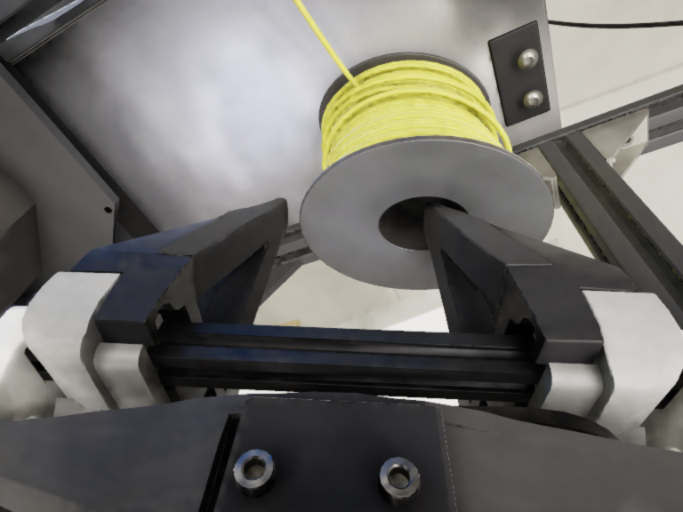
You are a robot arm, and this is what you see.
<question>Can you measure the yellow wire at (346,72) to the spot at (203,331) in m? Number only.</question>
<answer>0.146</answer>
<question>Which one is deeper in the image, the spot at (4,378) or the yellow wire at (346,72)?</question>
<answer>yellow wire at (346,72)</answer>
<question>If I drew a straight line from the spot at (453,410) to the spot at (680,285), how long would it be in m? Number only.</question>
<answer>0.121</answer>
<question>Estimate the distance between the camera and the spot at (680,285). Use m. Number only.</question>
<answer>0.137</answer>
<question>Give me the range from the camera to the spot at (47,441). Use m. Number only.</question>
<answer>0.064</answer>
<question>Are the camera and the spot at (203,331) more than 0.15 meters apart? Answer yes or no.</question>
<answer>no</answer>
